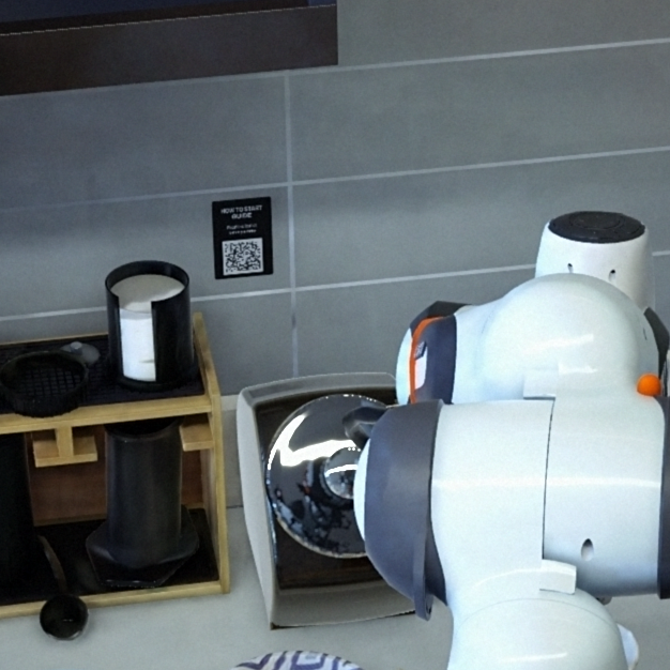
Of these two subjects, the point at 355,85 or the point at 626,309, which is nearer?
the point at 626,309

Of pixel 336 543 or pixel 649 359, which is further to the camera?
pixel 336 543

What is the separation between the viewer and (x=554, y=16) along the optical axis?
2629 mm

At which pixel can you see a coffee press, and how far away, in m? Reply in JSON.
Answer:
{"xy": [150, 513], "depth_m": 2.662}

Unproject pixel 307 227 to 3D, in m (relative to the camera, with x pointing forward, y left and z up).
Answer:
(2.697, 0.023, 0.089)

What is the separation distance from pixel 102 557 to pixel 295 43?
0.640 metres

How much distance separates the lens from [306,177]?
2.671m

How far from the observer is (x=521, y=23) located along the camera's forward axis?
2.627 m

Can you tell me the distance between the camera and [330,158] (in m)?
2.665

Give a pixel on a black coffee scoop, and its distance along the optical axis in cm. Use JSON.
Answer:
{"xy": [71, 611], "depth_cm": 267.4}

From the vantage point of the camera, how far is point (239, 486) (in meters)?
2.797

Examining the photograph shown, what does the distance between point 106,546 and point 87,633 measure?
0.273 ft

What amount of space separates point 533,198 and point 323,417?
28.6cm

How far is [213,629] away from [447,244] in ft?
1.240

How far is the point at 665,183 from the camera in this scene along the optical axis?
2.730 m

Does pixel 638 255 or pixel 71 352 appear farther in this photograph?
pixel 71 352

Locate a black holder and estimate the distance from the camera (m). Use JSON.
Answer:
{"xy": [146, 341], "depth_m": 2.598}

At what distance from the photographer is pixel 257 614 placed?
2679 millimetres

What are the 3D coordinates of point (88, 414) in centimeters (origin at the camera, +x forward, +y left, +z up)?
(259.5, 19.7, -6.4)

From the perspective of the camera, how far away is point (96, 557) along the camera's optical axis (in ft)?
8.854
